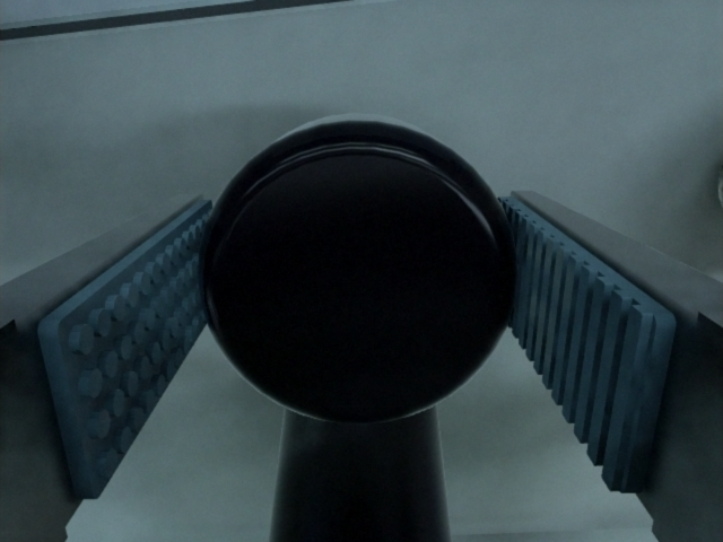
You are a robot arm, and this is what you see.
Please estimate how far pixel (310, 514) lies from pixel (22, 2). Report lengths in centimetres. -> 14.6cm.
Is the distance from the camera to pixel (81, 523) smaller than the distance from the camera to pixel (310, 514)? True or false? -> False.
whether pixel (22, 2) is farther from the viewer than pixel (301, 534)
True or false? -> False.
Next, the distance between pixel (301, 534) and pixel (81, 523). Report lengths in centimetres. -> 23.4cm.
